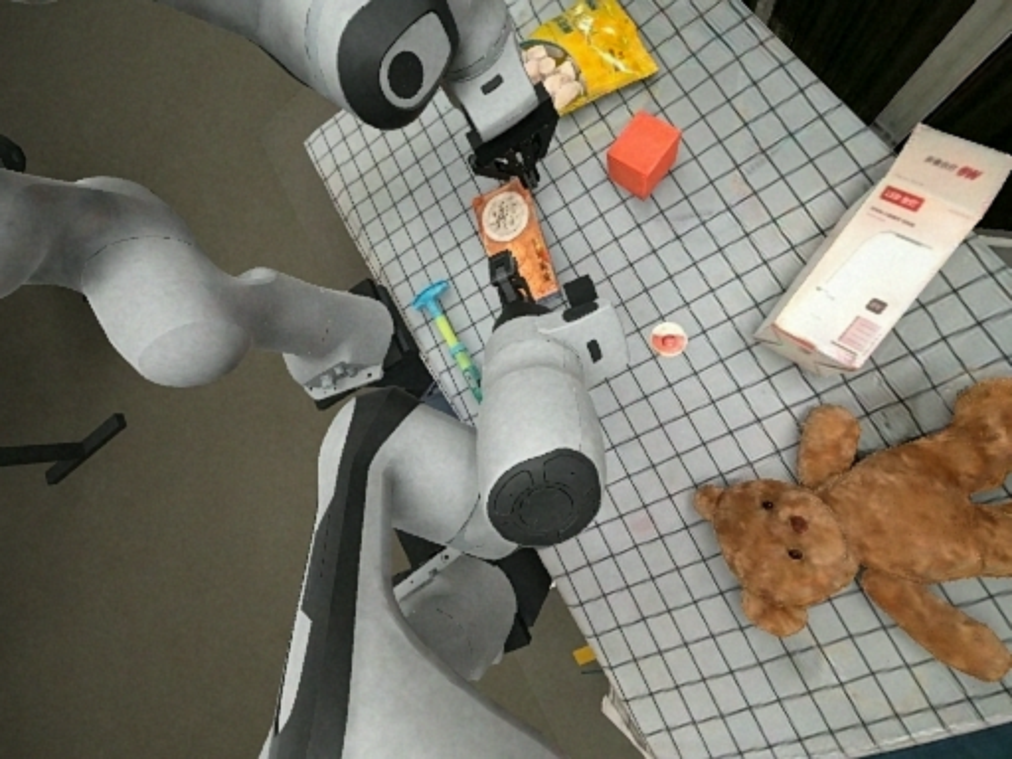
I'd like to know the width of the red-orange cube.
The red-orange cube measures 88 mm across.

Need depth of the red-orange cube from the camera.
The depth of the red-orange cube is 545 mm.

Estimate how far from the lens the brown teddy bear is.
The distance between the lens and the brown teddy bear is 451 mm.

